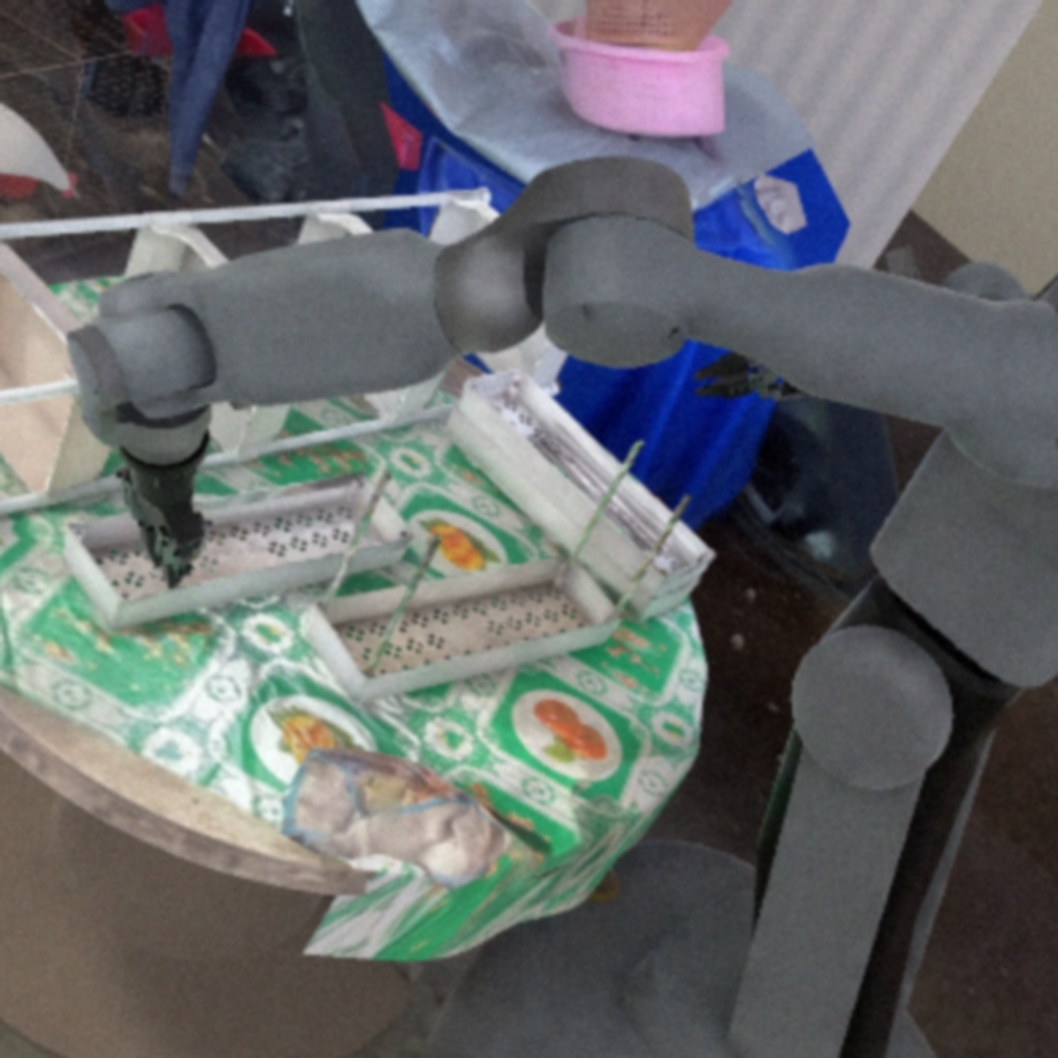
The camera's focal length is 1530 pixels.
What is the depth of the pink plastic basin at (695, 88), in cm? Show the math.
True size ~ 25.3 cm
Edge pixels: (558, 67), (724, 91)
Size in pixels = sqrt((724 - 558)**2 + (91 - 67)**2) = 168 px
Distance = focal length * true size / size in pixels = 1530 * 25.3 / 168 = 230.4 cm
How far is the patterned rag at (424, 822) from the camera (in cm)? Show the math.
True size ~ 20.1 cm
Edge pixels: (287, 787), (509, 845)
Size in pixels = sqrt((509 - 287)**2 + (845 - 787)**2) = 229 px
Distance = focal length * true size / size in pixels = 1530 * 20.1 / 229 = 134.3 cm
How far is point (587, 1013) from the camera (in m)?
1.607
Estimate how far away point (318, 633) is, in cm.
142.0
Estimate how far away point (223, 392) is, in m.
1.063
